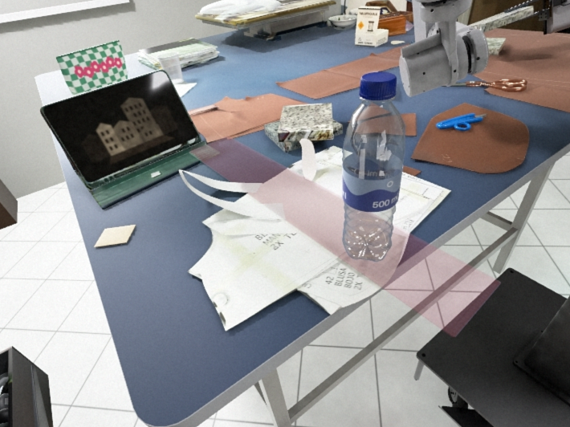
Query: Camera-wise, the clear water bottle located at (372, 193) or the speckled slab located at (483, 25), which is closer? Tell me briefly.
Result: Going with the clear water bottle.
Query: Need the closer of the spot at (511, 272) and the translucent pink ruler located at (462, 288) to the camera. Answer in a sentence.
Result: It looks like the translucent pink ruler located at (462, 288) is nearer.
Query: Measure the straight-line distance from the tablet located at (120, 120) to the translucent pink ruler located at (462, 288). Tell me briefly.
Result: 66.2 cm or so.
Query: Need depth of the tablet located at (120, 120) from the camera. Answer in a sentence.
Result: That's 65.8 cm.
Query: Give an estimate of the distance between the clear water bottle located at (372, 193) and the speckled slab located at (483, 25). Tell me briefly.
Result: Looks like 84.6 cm.
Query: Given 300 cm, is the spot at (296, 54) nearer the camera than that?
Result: Yes
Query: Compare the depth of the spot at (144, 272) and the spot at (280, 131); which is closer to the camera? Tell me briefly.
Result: Should be the spot at (144, 272).
